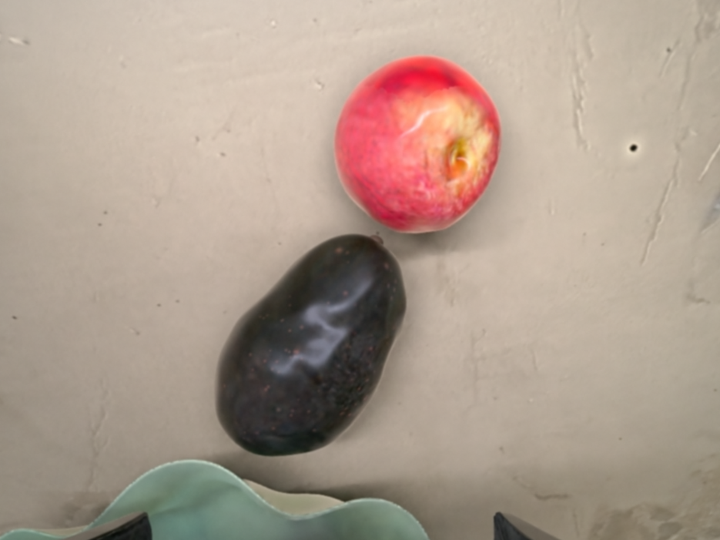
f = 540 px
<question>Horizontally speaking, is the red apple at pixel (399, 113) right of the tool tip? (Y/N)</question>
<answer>Y.</answer>
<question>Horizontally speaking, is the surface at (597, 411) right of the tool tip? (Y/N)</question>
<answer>Y.</answer>
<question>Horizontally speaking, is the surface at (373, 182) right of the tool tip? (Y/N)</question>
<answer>Y.</answer>
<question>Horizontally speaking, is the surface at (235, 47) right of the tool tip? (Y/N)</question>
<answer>N.</answer>
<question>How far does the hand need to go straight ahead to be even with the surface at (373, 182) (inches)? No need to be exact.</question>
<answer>2 inches.</answer>
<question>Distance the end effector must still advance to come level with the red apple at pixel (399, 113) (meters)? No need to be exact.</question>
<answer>0.04 meters.</answer>
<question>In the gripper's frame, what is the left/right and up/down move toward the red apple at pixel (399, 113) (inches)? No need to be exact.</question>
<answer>Right by 1 inch, then up by 4 inches.</answer>
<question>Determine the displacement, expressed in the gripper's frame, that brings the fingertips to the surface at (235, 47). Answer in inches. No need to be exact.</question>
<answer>The gripper should go 1 inch left, 5 inches up and 3 inches forward.</answer>
